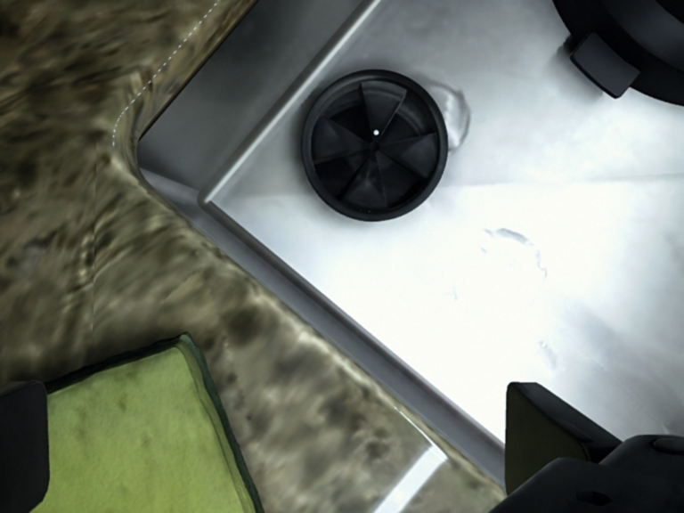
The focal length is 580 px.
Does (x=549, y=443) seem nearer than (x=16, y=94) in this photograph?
Yes

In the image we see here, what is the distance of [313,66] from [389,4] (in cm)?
5.9

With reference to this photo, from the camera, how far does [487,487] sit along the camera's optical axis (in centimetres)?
19.4

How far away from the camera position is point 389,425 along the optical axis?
0.19 metres

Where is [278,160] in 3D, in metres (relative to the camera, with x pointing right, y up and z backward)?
(-0.038, 0.057, -0.346)

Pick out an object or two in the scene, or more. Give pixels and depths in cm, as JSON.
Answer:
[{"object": "black sink stopper", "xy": [421, 124], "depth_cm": 34.5}]

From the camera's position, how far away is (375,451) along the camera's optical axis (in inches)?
7.59

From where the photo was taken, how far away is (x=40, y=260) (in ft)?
0.62

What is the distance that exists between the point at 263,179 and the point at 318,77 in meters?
0.07

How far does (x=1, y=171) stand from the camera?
0.19m

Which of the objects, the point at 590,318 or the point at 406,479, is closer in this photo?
the point at 406,479

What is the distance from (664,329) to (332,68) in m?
0.26

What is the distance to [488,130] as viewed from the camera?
351 millimetres

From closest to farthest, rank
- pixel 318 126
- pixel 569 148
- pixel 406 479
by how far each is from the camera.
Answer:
pixel 406 479
pixel 318 126
pixel 569 148

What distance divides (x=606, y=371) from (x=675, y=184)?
0.12m

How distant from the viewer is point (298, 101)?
345mm

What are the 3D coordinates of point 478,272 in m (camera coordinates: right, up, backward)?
(0.083, -0.010, -0.352)

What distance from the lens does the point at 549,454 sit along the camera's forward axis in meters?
0.08
